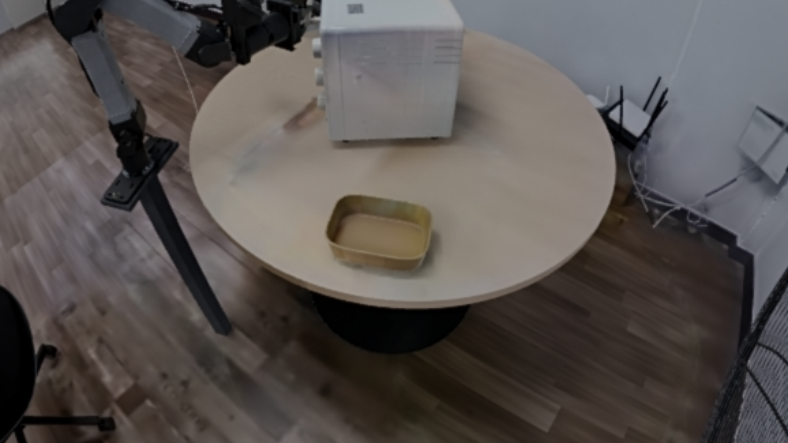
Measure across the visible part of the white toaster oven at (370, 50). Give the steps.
True size: about 27.1 cm
Edge pixels: (312, 51), (461, 49)
Size in pixels = sqrt((461 - 312)^2 + (51 - 49)^2) = 149 px
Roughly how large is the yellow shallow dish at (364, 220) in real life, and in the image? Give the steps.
True size: about 17.1 cm
Edge pixels: (327, 223), (429, 240)
Size in pixels = sqrt((429 - 327)^2 + (240 - 223)^2) = 103 px
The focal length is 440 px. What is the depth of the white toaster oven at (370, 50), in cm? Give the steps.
Depth = focal length * true size / size in pixels = 440 * 27.1 / 149 = 80.0 cm
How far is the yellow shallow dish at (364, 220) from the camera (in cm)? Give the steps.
Depth = focal length * true size / size in pixels = 440 * 17.1 / 103 = 73.0 cm
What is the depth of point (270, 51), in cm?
124.6
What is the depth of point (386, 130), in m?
0.874
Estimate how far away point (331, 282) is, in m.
0.672
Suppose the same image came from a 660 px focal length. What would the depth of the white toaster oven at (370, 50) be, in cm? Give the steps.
Depth = focal length * true size / size in pixels = 660 * 27.1 / 149 = 120.0 cm
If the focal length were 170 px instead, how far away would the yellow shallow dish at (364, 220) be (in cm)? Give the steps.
Depth = focal length * true size / size in pixels = 170 * 17.1 / 103 = 28.2 cm
